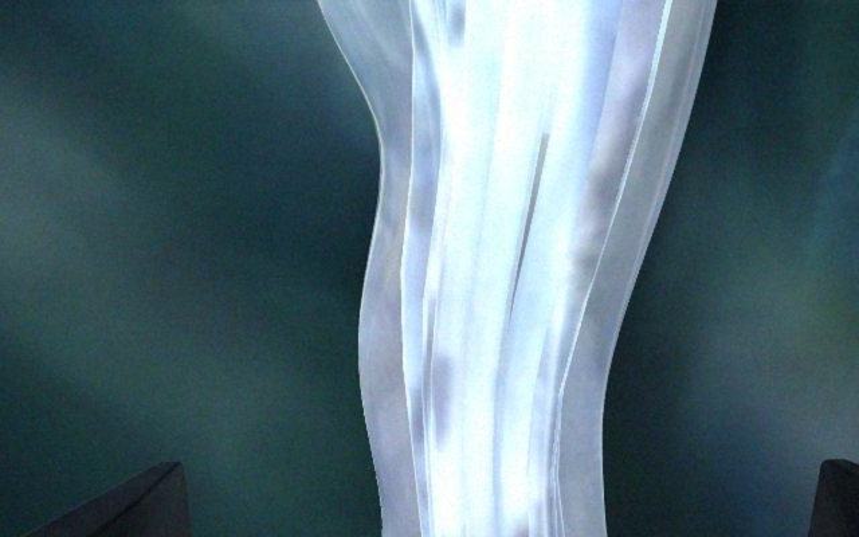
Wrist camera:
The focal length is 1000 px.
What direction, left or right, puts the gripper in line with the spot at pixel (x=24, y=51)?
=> Going by the photo, left.
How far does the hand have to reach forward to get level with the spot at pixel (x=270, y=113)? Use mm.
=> 66 millimetres more.
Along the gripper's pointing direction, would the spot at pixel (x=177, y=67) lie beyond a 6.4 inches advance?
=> no
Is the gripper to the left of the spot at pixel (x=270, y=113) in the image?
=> no
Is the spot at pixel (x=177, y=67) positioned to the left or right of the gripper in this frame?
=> The spot at pixel (x=177, y=67)? left.
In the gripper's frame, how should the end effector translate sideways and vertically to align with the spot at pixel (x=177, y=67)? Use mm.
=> Move the gripper 52 millimetres left and 41 millimetres up.
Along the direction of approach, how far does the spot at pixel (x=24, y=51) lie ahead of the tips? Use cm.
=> Estimated 6.6 centimetres.
